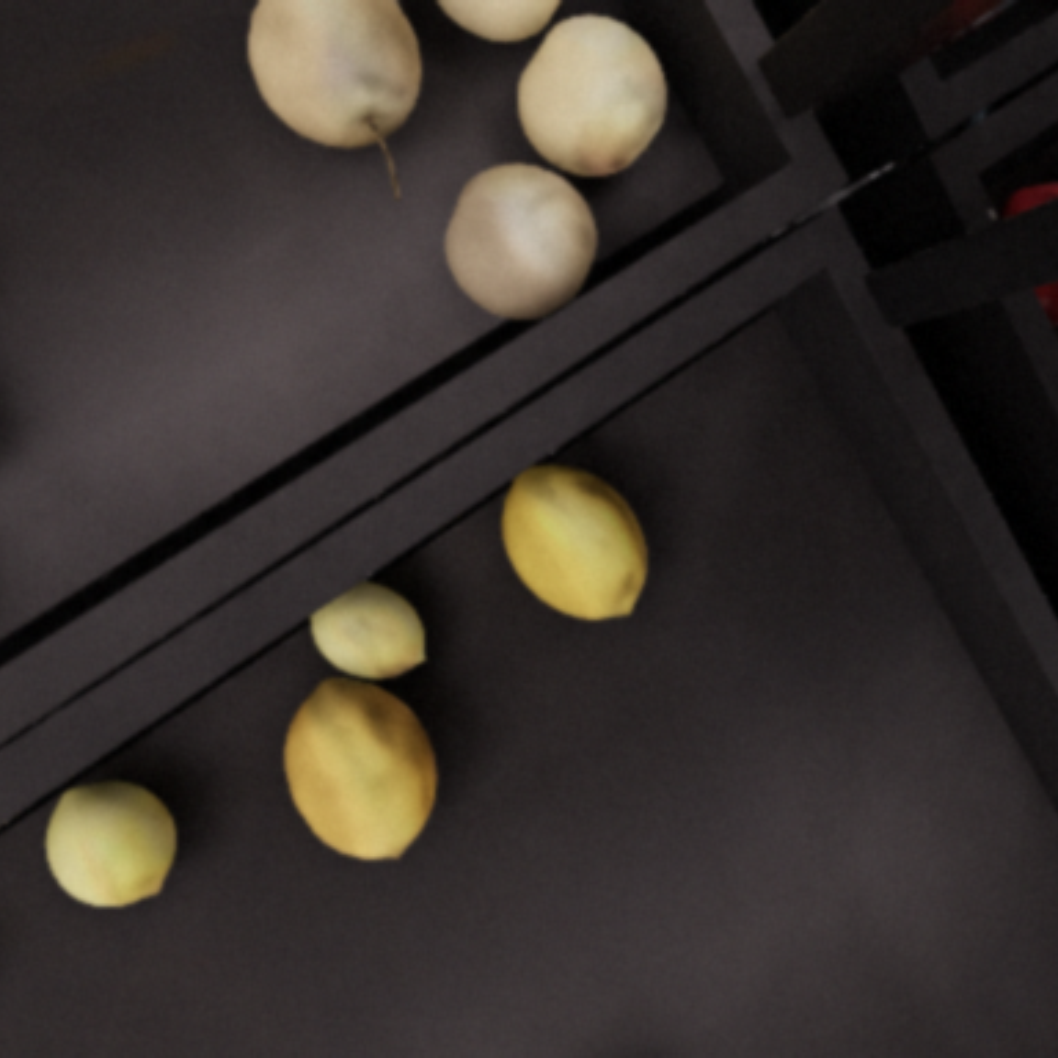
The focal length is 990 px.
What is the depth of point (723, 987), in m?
0.58
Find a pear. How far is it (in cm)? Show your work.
Pixel: (588, 64)
Edge pixels: (551, 162), (637, 33)
Apparent size = √((637 - 551)² + (162 - 33)²) = 155 px
Actual size ≈ 7.3 cm
Distance from the camera = focal length · actual size / apparent size = 990 · 7.3 / 155 = 46.6 cm
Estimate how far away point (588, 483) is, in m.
0.49
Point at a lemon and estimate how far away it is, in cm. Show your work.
Pixel: (119, 822)
Edge pixels: (111, 782), (111, 906)
Apparent size = 906 - 782 = 124 px
Actual size ≈ 5.2 cm
Distance from the camera = focal length · actual size / apparent size = 990 · 5.2 / 124 = 41.5 cm
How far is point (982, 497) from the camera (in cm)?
56.6
